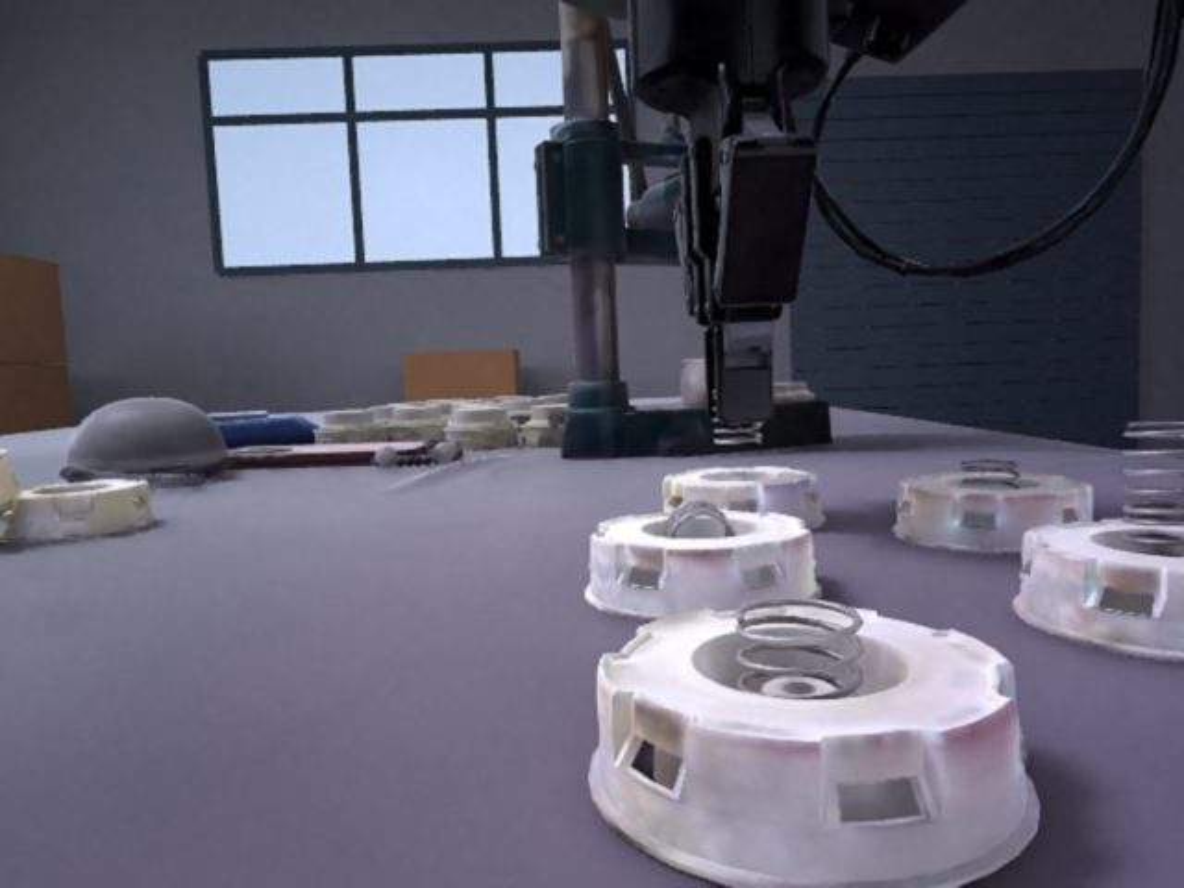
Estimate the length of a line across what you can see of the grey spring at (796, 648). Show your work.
Actual size: about 1.9 cm
Edges: (742, 648), (861, 648)
Apparent size = 861 - 742 = 119 px
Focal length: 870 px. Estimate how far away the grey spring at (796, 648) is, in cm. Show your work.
Depth = focal length * actual size / apparent size = 870 * 1.9 / 119 = 13.9 cm
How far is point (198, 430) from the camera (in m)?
0.573
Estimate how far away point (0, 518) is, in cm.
37.5
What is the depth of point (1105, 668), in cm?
17.4
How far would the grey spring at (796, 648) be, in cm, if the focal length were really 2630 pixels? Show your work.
Depth = focal length * actual size / apparent size = 2630 * 1.9 / 119 = 42.0 cm
